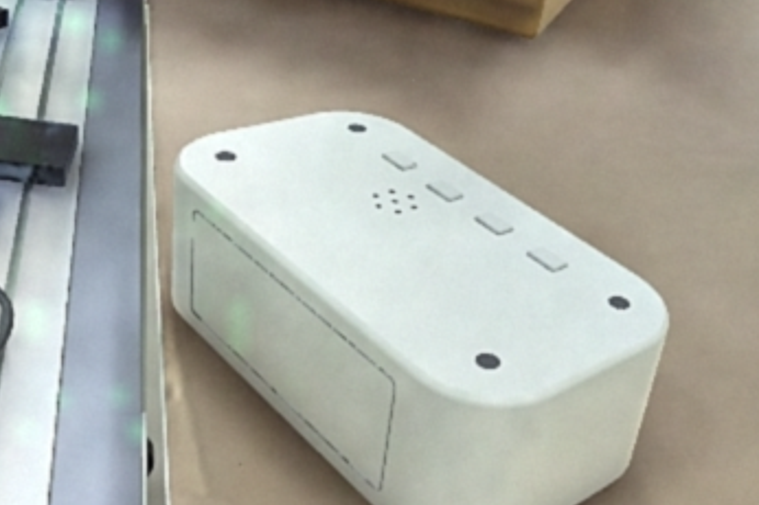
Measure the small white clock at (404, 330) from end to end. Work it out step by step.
Actual size ≈ 13.7 cm
Edges: (173, 183), (624, 471)
Apparent size = √((624 - 173)² + (471 - 183)²) = 535 px
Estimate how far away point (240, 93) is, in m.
0.432
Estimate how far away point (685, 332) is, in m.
0.334
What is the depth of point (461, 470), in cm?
22.5
